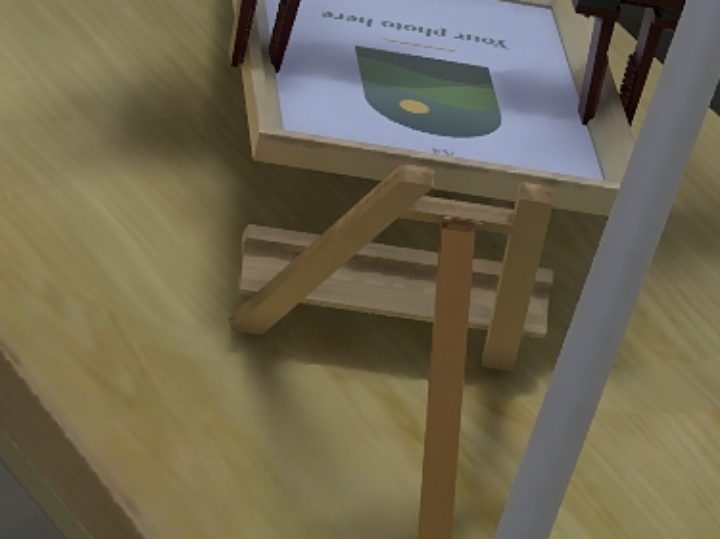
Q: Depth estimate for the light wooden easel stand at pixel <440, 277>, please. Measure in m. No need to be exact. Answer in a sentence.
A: The light wooden easel stand at pixel <440, 277> sits about 2.1m away.
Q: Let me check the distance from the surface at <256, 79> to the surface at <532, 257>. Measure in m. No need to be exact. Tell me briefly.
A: Roughly 0.2m.
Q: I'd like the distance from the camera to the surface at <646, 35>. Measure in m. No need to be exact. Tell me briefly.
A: Approximately 2.4m.
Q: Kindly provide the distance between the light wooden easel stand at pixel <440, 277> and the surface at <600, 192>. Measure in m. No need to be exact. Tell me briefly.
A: Around 0.2m.
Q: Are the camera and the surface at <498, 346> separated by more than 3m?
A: no
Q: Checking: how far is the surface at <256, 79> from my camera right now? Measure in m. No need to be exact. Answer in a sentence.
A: I'd estimate 2.3m.
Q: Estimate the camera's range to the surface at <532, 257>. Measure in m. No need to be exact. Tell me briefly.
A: Depth: 2.2m.
